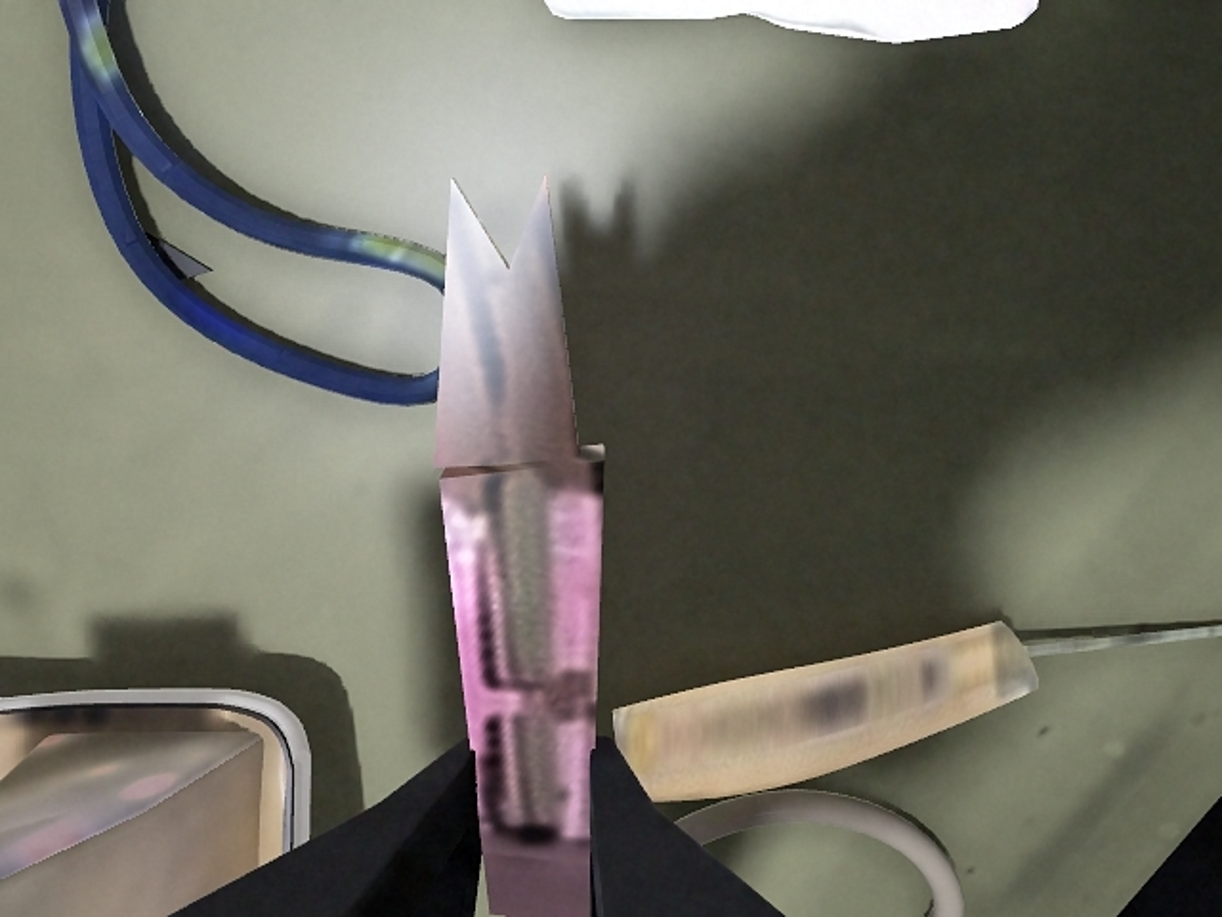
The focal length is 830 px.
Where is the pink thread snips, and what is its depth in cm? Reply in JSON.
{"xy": [529, 772], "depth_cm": 12.5}
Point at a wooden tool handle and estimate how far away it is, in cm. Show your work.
Position in the image: (707, 721)
Edge pixels: (909, 644), (929, 735)
Apparent size = √((929 - 909)² + (735 - 644)²) = 93 px
True size ≈ 2.0 cm
Depth = focal length · true size / apparent size = 830 · 2.0 / 93 = 17.8 cm
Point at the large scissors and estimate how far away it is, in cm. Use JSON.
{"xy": [944, 879], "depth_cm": 20.7}
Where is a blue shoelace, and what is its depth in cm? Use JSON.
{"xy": [104, 83], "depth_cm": 15.3}
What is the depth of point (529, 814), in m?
0.13
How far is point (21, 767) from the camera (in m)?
0.16
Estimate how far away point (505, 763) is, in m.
0.12
